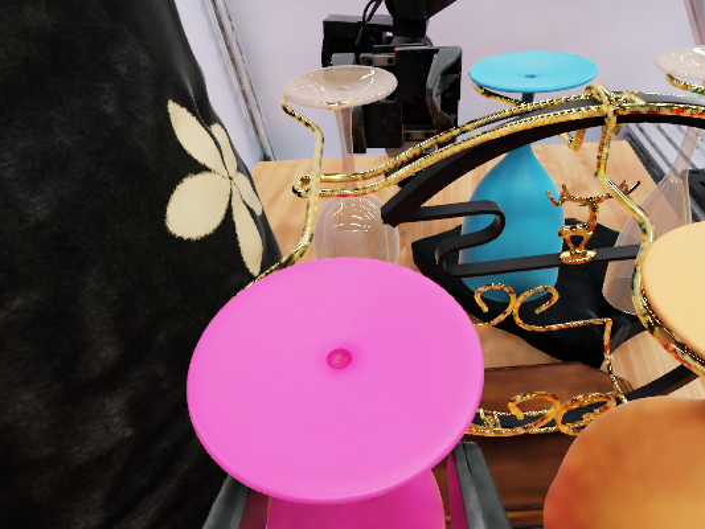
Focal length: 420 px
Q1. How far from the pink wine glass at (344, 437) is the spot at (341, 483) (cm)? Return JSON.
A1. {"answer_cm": 1.1}

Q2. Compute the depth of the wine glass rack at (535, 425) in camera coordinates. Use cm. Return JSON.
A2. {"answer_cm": 25.4}

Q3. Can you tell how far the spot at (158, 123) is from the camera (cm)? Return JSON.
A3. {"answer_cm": 20.9}

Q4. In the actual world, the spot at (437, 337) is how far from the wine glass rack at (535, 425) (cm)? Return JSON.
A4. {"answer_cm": 18.4}

